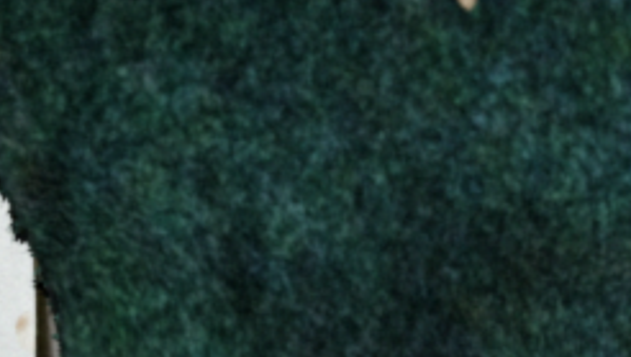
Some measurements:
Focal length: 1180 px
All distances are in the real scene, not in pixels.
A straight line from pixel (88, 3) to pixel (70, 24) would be 0.2 centimeters long.
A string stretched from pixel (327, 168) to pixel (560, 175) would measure 1.6 centimeters.
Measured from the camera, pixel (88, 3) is 7.8 centimeters away.
